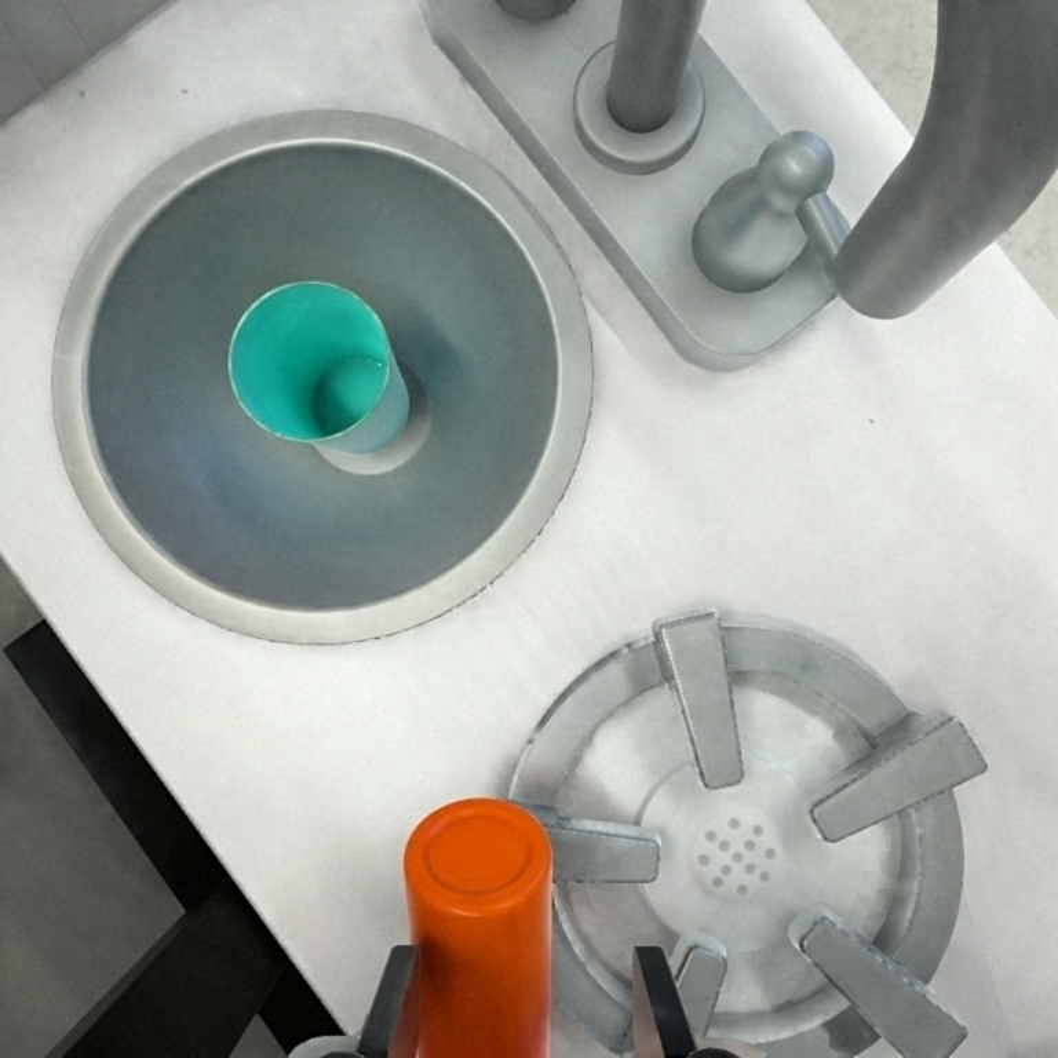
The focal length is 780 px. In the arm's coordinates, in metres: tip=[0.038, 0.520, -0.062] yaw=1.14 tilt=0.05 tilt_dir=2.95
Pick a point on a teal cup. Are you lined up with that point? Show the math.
Teal cup: pixel (345, 394)
Where the gripper would land: (528, 969)
Gap right in the picture ≈ -0.072 m
Gap up in the picture ≈ 0.156 m
Picture right, in the arm's axes = (cos(yaw), sin(yaw)) = (cos(1.14), sin(1.14)) = (0.418, 0.909)
Picture up, in the arm's axes = (-sin(yaw), cos(yaw)) = (-0.909, 0.418)
Move = gap right * picture right + gap up * picture up = -0.072 * (0.418, 0.909) + 0.156 * (-0.909, 0.418) = (-0.172, 0.000) m
Goal = tip + move = (0.038, 0.520) + (-0.172, 0.000) = (-0.134, 0.520) m
Distance to move = sqrt((-0.172)^2 + 0.000^2) = 0.172 m
Lined up (within 0.02 m)? 0.172 >= 0.02, so no
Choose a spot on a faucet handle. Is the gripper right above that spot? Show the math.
Faucet handle: pixel (745, 218)
Where the gripper would land: (528, 969)
Gap right in the picture ≈ 0.053 m
Gap up in the picture ≈ 0.179 m
Picture right, in the arm's axes = (cos(yaw), sin(yaw)) = (cos(1.14), sin(1.14)) = (0.418, 0.909)
Picture up, in the arm's axes = (-sin(yaw), cos(yaw)) = (-0.909, 0.418)
Move = gap right * picture right + gap up * picture up = 0.053 * (0.418, 0.909) + 0.179 * (-0.909, 0.418) = (-0.141, 0.123) m
Goal = tip + move = (0.038, 0.520) + (-0.141, 0.123) = (-0.103, 0.643) m
Distance to move = sqrt((-0.141)^2 + 0.123^2) = 0.187 m
Lined up (within 0.02 m)? 0.187 >= 0.02, so no
